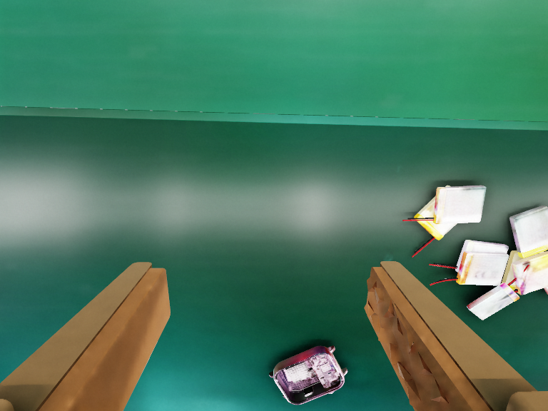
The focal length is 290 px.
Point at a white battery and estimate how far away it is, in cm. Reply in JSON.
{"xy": [487, 309], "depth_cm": 19.1}
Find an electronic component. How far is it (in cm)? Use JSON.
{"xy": [310, 379], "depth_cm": 21.2}
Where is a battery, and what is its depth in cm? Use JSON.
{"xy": [439, 228], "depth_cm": 17.8}
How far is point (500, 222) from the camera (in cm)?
18.3
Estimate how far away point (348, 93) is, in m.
0.16
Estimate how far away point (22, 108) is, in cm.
15.8
